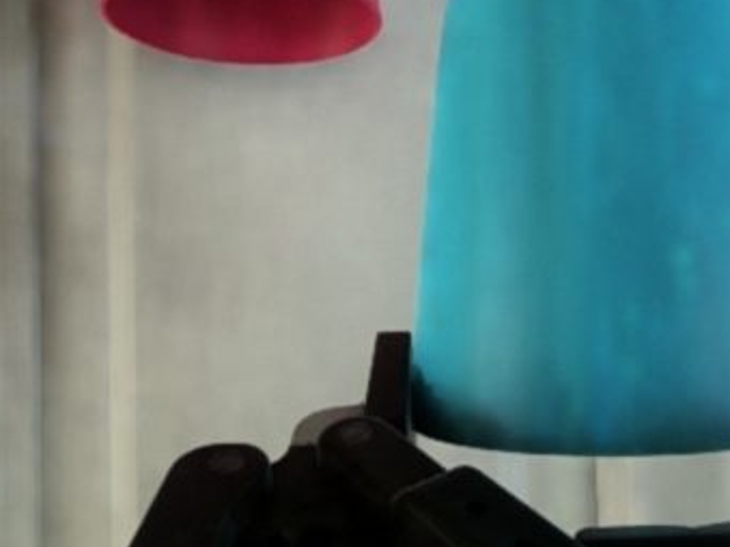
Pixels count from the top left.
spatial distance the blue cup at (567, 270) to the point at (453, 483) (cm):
3.9
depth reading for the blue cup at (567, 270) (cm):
11.6
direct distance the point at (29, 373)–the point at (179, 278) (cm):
6.3
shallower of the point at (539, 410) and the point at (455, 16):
point at (539, 410)
